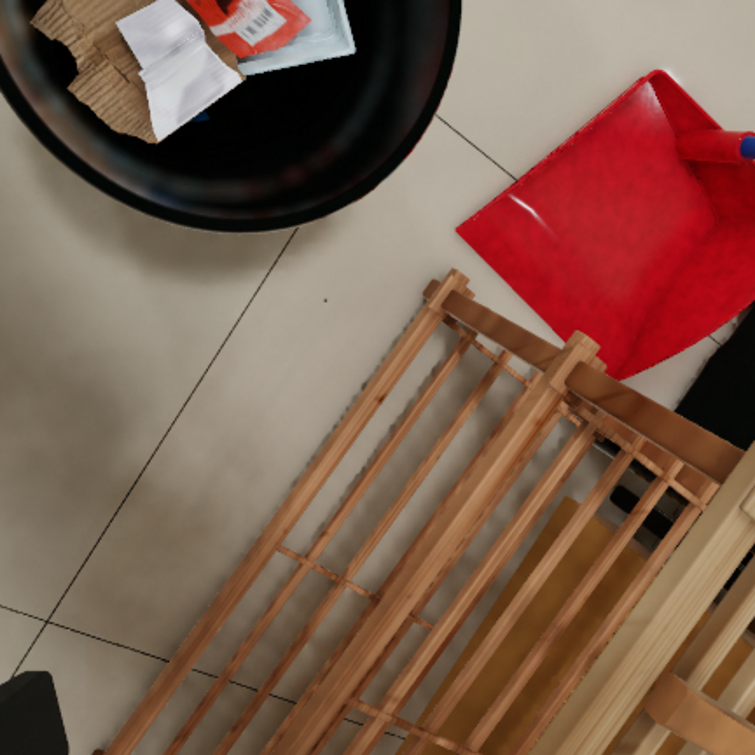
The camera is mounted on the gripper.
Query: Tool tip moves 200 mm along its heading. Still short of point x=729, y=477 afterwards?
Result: yep
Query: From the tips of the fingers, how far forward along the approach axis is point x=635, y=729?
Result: about 27.8 cm
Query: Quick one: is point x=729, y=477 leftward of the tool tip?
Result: nope
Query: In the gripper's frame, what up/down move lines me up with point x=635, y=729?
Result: 28.8 cm down
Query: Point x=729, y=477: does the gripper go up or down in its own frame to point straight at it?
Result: down
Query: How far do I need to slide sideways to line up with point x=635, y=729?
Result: 10.7 cm to the right
